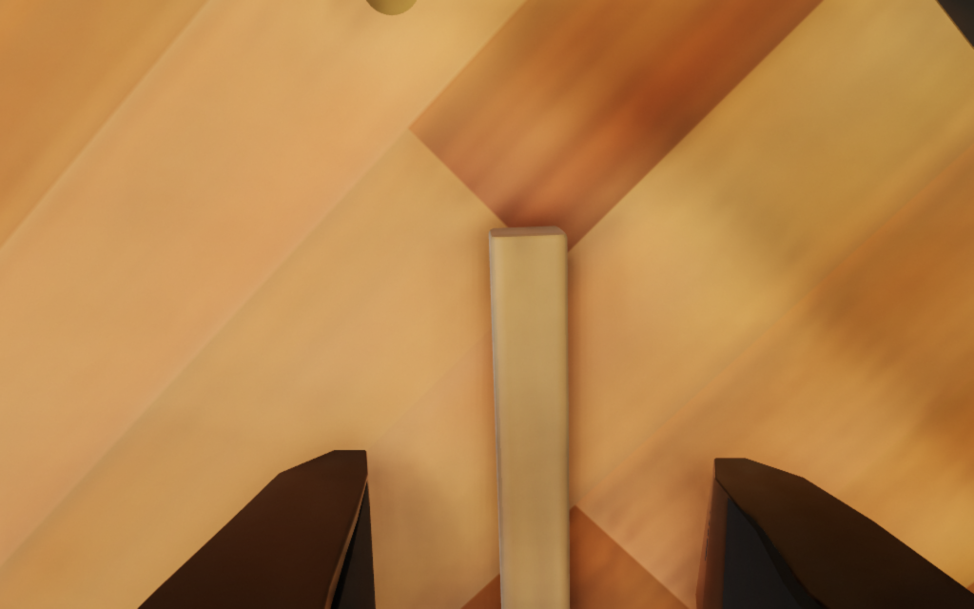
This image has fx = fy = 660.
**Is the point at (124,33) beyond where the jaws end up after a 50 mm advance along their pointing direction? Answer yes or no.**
No

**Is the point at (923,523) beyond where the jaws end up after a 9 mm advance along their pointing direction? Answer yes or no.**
Yes

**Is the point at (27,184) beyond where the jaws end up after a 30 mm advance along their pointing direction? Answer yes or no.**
No

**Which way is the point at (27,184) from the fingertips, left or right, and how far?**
Left: 0.072 m

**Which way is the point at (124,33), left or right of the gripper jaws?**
Left

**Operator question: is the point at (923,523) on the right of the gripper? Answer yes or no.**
Yes

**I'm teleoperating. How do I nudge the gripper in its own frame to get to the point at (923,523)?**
Right: 0.066 m, down: 0.011 m, forward: 0.022 m

